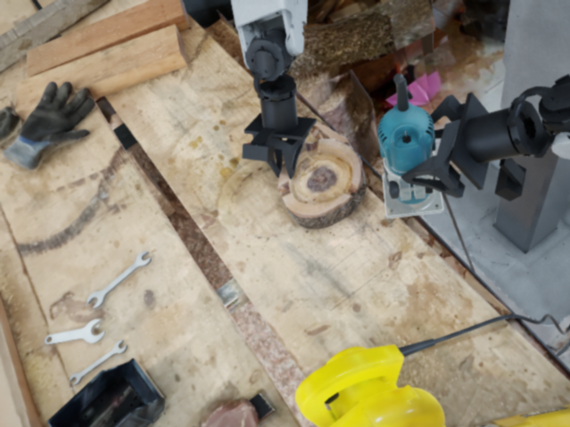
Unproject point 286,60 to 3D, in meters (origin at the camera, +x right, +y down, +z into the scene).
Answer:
(0.003, -0.222, 0.772)

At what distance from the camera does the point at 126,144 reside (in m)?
2.371

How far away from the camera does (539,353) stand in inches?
29.11

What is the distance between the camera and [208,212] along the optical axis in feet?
3.274

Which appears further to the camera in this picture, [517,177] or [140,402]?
[140,402]

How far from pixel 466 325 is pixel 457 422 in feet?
0.450

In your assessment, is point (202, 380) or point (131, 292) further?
point (131, 292)

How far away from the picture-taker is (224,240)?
959 mm

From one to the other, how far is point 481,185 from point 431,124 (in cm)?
9.7

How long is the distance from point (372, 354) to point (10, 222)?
2.730ft

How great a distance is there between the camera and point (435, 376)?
29.85 inches

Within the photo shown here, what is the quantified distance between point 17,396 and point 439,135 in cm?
77.4

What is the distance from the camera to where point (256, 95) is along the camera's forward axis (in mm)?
1113

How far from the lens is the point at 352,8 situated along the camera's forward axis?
228.3cm

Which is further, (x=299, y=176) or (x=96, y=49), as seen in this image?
(x=96, y=49)

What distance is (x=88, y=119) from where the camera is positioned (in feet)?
3.964

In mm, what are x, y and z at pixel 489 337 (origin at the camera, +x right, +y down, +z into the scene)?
(294, 178, 766)
